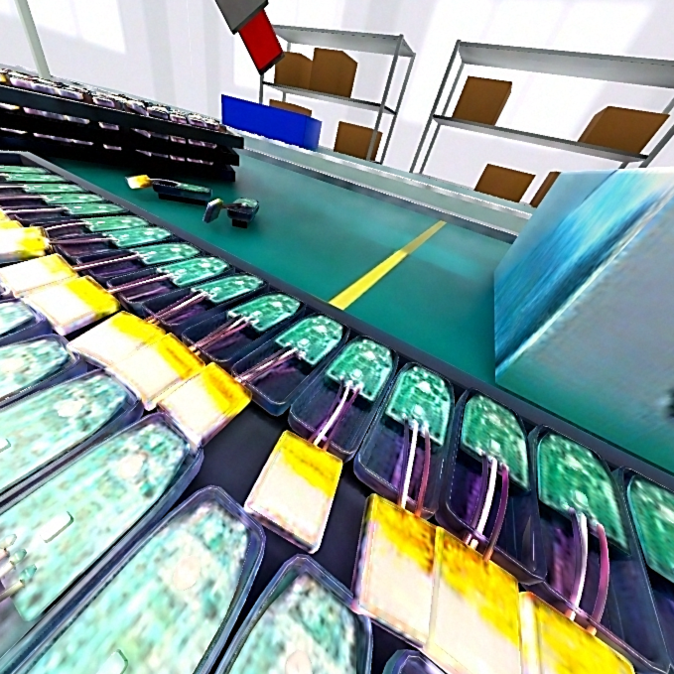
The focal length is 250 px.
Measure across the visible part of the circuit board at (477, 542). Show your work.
True size ≈ 2.2 cm
Edges: (434, 538), (543, 550)
Apparent size = √((543 − 434)² + (550 − 538)²) = 110 px
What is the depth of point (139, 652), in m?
0.03
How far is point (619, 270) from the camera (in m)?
0.08
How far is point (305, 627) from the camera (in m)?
0.04
